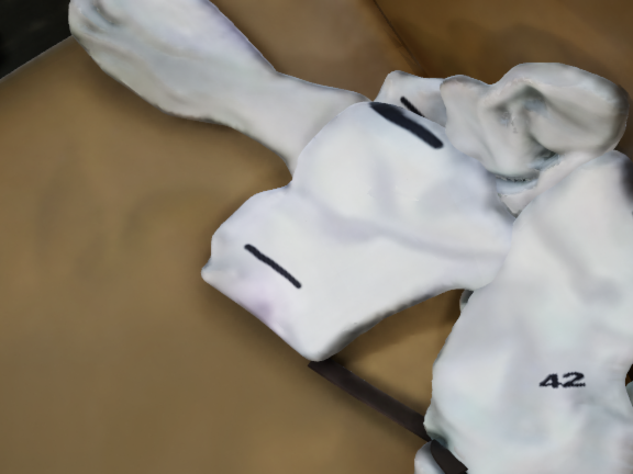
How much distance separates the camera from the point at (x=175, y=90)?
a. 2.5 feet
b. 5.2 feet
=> b
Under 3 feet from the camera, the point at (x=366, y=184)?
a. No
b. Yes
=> a
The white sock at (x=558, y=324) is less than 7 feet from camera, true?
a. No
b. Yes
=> b
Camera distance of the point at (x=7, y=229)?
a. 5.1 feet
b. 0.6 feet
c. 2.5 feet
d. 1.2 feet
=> a
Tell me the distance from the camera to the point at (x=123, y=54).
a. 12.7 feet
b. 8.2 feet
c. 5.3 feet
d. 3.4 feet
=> c
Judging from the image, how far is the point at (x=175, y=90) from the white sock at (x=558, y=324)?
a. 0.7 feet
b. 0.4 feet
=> a
